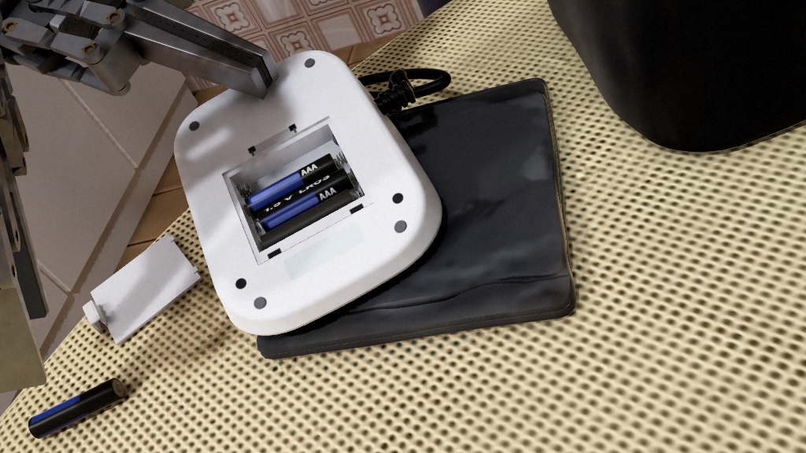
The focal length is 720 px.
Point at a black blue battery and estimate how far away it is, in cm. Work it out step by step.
Pixel: (55, 415)
Endpoints: (29, 431), (122, 385)
Size in pixels = sqrt((122 - 29)^2 + (431 - 385)^2) = 104 px
Real size: about 4.5 cm
Depth = focal length * real size / size in pixels = 720 * 4.5 / 104 = 31.2 cm
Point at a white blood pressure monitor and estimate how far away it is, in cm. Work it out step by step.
Pixel: (232, 170)
Endpoints: (194, 224), (413, 154)
Size in pixels = sqrt((413 - 194)^2 + (224 - 154)^2) = 230 px
Real size: about 10.0 cm
Depth = focal length * real size / size in pixels = 720 * 10.0 / 230 = 31.3 cm
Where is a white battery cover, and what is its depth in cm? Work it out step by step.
Pixel: (130, 297)
Endpoints: (92, 327), (184, 255)
Size in pixels = sqrt((184 - 92)^2 + (327 - 255)^2) = 117 px
Real size: about 5.7 cm
Depth = focal length * real size / size in pixels = 720 * 5.7 / 117 = 35.1 cm
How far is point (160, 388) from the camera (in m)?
0.323
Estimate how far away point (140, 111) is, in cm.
208.9
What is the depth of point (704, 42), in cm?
25.4
